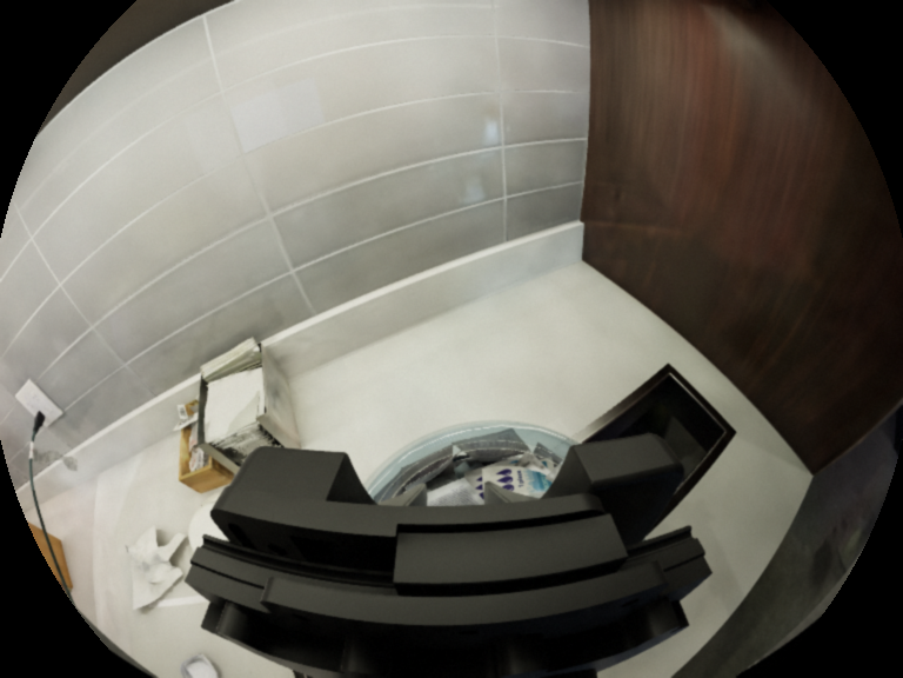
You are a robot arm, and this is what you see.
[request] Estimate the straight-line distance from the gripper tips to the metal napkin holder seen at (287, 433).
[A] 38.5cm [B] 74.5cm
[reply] A
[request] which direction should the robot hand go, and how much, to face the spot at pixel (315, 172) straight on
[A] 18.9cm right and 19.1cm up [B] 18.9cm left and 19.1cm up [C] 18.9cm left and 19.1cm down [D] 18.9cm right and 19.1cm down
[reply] B
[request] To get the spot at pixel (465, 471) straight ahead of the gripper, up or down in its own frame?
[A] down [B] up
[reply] A
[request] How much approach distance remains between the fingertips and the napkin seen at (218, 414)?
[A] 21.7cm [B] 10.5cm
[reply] A
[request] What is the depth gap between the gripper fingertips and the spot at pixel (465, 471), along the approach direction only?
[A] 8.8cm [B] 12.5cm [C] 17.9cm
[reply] A
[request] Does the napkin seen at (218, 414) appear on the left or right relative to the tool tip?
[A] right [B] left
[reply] B
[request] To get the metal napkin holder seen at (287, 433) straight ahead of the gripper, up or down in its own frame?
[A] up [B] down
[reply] B
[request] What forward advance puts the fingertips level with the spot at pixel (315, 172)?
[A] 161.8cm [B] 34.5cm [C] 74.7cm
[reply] B
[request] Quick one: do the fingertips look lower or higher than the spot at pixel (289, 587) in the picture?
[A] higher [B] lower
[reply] A
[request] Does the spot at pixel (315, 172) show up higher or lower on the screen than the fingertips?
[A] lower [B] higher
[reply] B
